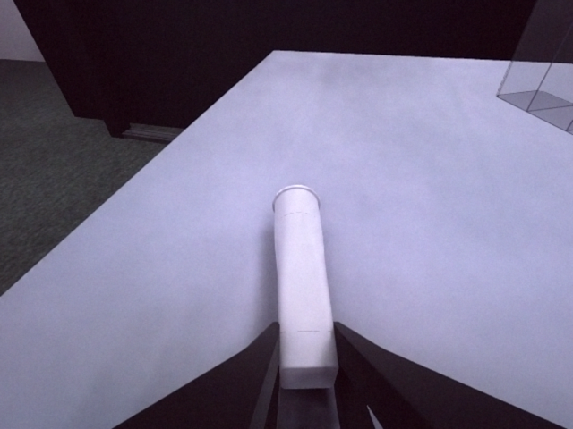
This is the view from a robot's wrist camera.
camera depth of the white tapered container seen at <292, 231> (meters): 0.128
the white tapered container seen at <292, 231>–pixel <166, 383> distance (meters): 0.075
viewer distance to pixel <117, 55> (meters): 1.374
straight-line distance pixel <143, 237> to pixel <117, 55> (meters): 1.587
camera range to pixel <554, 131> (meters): 0.247
